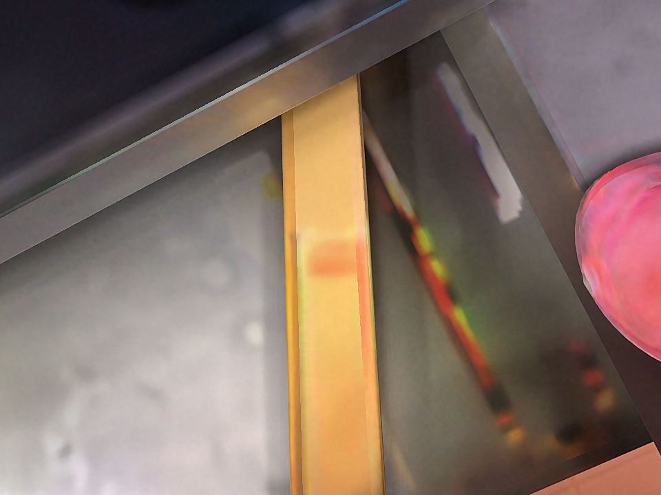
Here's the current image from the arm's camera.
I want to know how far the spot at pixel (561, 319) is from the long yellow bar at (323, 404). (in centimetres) ~9.0 centimetres
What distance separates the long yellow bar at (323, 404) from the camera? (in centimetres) ~16.5 centimetres
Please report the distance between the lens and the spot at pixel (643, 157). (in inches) ~5.1 inches
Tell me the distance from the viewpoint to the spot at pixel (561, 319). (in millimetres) ~180 millimetres
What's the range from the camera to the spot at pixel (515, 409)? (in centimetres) ~18.0 centimetres
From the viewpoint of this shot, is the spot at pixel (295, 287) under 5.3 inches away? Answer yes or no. no
